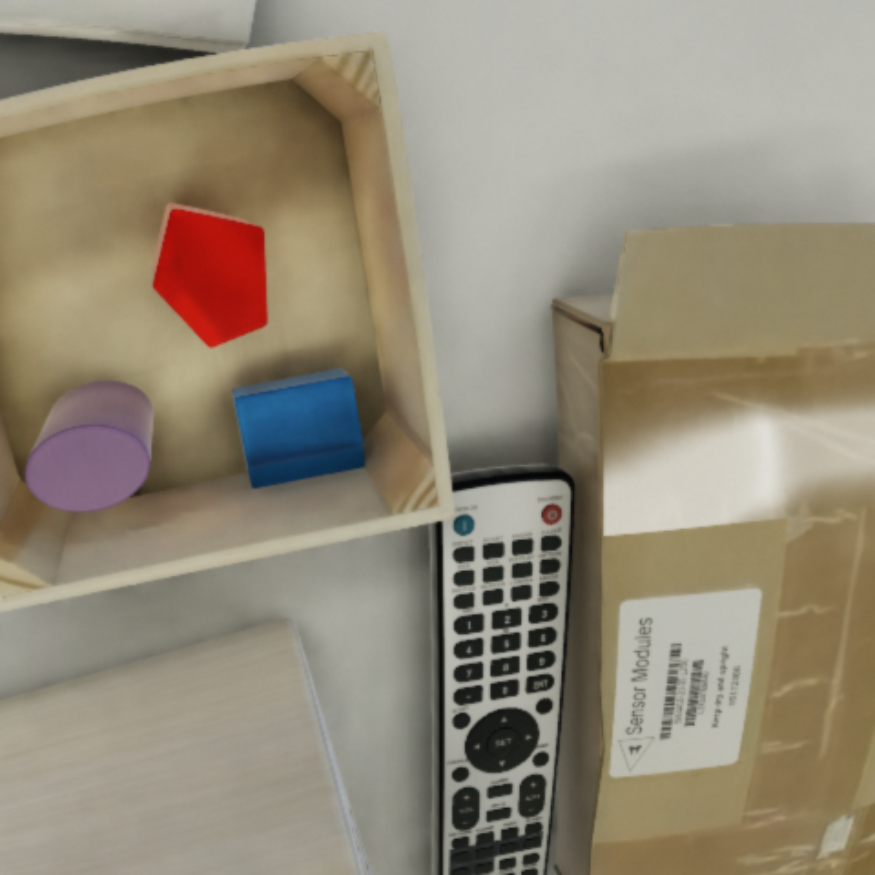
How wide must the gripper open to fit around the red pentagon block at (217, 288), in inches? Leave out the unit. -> 1.1
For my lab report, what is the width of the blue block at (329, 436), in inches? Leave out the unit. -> 1.4
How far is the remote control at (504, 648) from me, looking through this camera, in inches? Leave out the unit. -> 12.7
